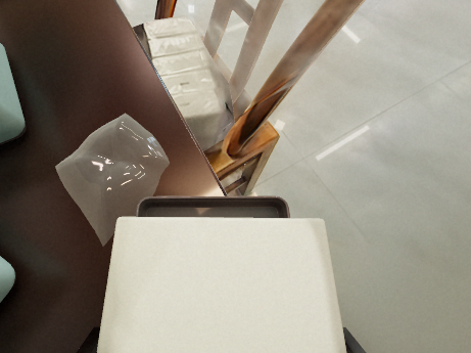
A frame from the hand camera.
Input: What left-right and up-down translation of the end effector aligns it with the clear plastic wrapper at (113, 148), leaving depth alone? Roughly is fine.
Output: Left: 8 centimeters, then up: 8 centimeters.
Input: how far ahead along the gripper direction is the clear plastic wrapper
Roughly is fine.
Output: 9 centimeters.
